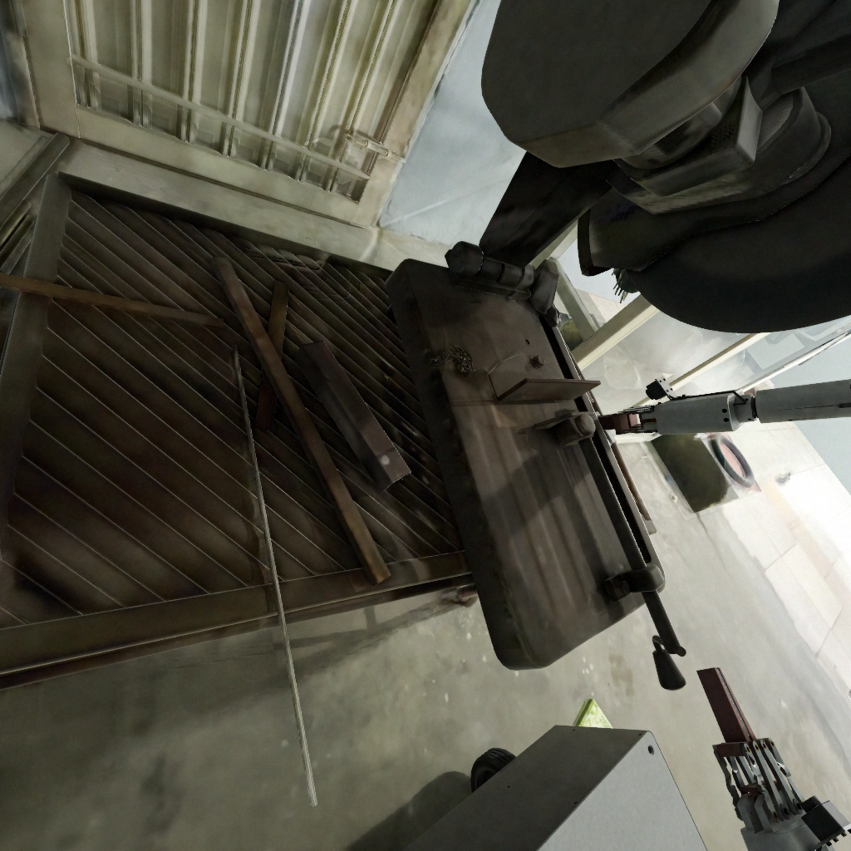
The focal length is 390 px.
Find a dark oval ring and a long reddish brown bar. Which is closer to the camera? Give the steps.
Dark oval ring: pixel (747, 483), depth ≈ 176.4 cm
Long reddish brown bar: pixel (373, 457), depth ≈ 38.6 cm
Comparison: 38.6 < 176.4
Closer to the camera: long reddish brown bar
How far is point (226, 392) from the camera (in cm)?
37.0
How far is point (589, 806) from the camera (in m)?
0.502
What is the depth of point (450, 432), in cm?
42.2
